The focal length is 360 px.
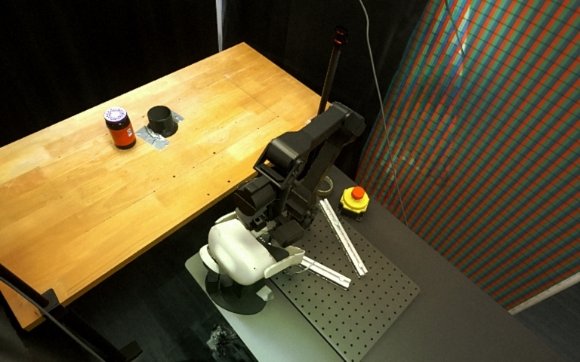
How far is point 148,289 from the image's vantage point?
5.846ft

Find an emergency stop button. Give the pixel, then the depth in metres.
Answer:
[358,198], 1.105 metres

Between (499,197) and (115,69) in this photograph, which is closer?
(499,197)

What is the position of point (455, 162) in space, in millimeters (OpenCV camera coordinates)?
(678, -76, 1485)

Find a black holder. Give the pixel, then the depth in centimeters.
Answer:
(160,118), 129.2 centimeters

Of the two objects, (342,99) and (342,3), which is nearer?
(342,3)

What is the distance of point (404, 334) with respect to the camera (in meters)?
0.957

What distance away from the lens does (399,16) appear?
123.9 centimetres

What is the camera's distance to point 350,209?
3.681 ft

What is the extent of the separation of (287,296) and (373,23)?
985mm

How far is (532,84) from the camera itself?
114.1 cm

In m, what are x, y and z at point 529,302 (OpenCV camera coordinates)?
(1.061, 0.536, 1.598)

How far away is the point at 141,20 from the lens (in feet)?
4.986

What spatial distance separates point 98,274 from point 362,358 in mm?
713

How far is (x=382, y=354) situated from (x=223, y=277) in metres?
0.462

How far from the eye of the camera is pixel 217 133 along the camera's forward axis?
51.00 inches

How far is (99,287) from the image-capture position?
1762mm

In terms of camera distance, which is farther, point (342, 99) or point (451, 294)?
point (342, 99)

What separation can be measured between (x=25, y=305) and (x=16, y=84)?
86.2 centimetres
